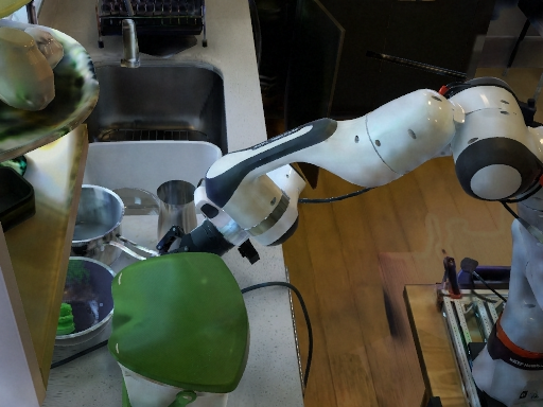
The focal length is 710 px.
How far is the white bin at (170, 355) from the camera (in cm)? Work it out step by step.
Real size ≈ 20.8 cm
Opposite edges: (111, 329), (250, 329)
Apparent size = 250 − 111 = 139 px
Depth = focal length × real size ÷ apparent size = 710 × 20.8 ÷ 139 = 106.2 cm
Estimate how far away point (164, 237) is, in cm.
137.0
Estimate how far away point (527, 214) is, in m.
1.12
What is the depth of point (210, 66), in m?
2.10
